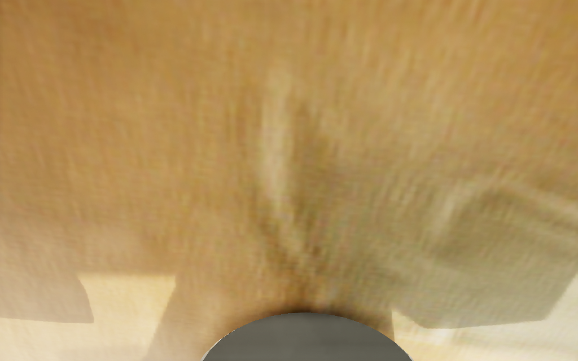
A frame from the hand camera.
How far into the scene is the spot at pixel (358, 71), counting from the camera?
6.8 cm
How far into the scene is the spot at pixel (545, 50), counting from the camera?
6.5 cm
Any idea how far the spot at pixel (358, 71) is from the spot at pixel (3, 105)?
4.6 cm
